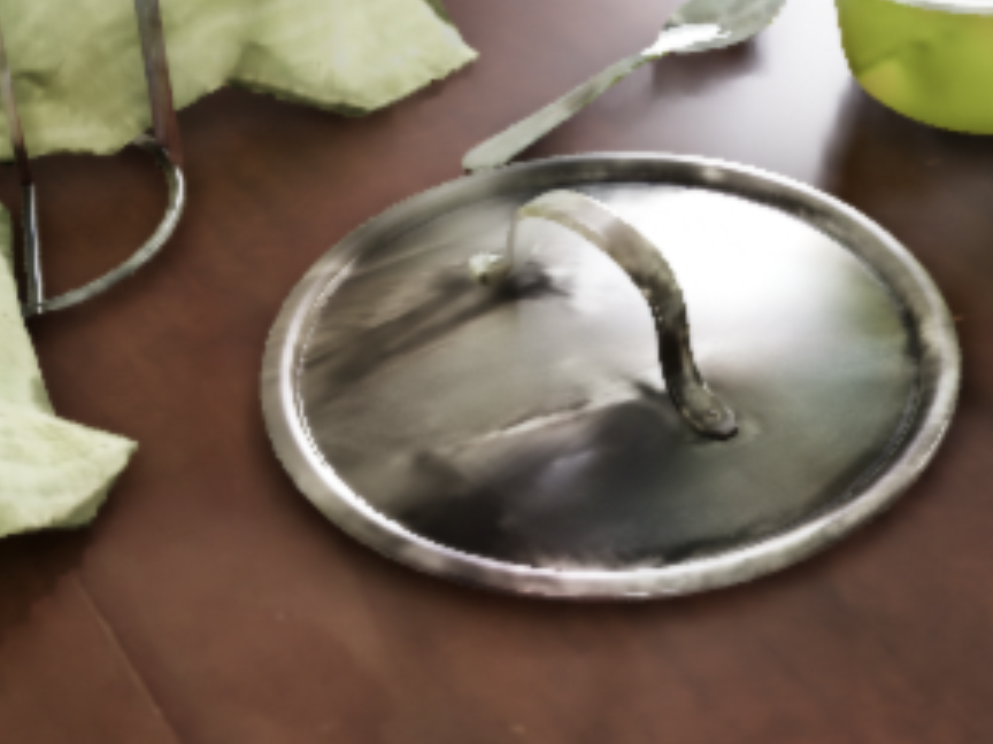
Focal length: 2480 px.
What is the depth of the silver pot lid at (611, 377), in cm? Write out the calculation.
Real size ≈ 19.2 cm
Endpoints: (262, 377), (957, 377)
Size in the image = 957 − 262 = 695 px
Depth = focal length × real size ÷ size in the image = 2480 × 19.2 ÷ 695 = 68.5 cm
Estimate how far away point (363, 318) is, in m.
0.720
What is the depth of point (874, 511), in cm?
64.2
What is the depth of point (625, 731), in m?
0.601
